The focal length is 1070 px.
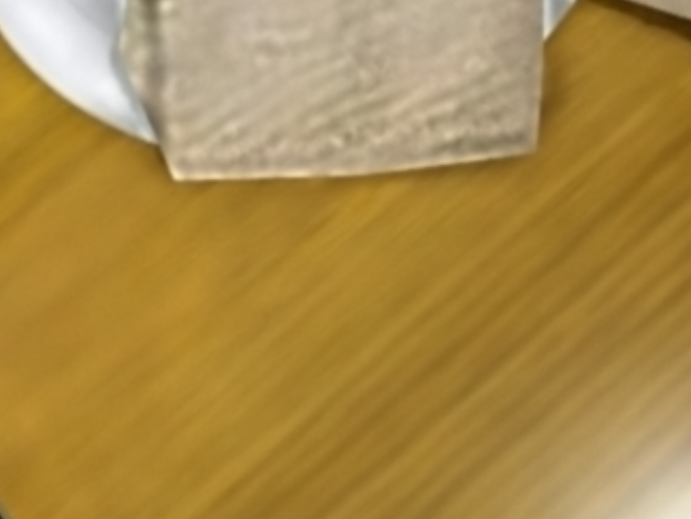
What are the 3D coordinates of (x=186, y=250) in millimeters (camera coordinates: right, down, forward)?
(-41, -2, 277)

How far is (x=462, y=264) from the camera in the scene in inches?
10.92

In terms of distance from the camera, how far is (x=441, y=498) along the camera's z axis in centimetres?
26.8

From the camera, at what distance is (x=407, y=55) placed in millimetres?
272

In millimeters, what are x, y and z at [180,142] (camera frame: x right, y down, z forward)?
(-43, -30, 274)

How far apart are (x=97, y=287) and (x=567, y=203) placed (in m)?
0.12

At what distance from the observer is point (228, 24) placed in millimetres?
268

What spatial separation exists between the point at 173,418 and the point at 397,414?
55 millimetres

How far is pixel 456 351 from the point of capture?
274 millimetres

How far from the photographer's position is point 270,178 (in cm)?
28.0

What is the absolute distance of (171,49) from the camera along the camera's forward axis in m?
0.27

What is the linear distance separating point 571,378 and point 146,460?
4.15 inches

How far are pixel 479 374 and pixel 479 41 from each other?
8.3cm

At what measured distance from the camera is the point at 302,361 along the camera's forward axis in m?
0.27

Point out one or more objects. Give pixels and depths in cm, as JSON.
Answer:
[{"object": "brown napkin", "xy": [304, 1], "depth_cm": 27.1}]
